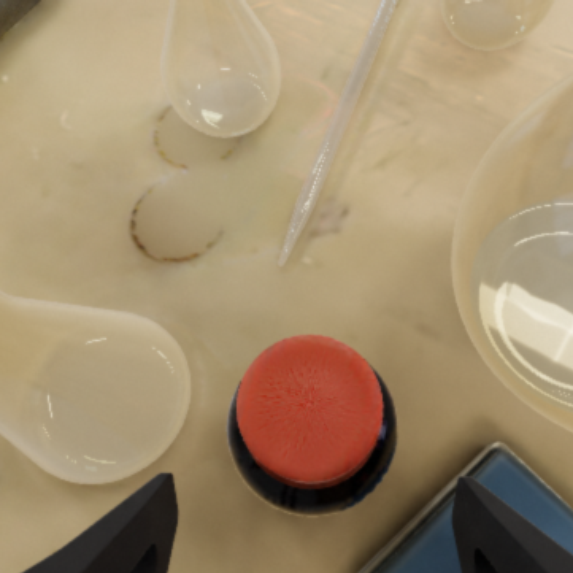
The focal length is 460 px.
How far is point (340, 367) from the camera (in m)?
0.092
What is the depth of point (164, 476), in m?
0.102
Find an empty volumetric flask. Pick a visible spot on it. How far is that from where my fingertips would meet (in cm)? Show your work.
Where the fingertips would meet: at (314, 495), depth ~ 10.8 cm
Empty volumetric flask: at (218, 45), depth ~ 18.8 cm
Ahead = object depth - fingertip depth = 18.8 - 10.8 = 8.0 cm
Right of the fingertips ~ -3.8 cm
Down from the fingertips ~ -15.3 cm
Straight-line distance = sqrt(ahead**2 + right**2 + down**2) = sqrt(8.0**2 + (-3.8)**2 + (-15.3)**2) = 17.7 cm
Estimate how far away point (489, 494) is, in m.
0.094
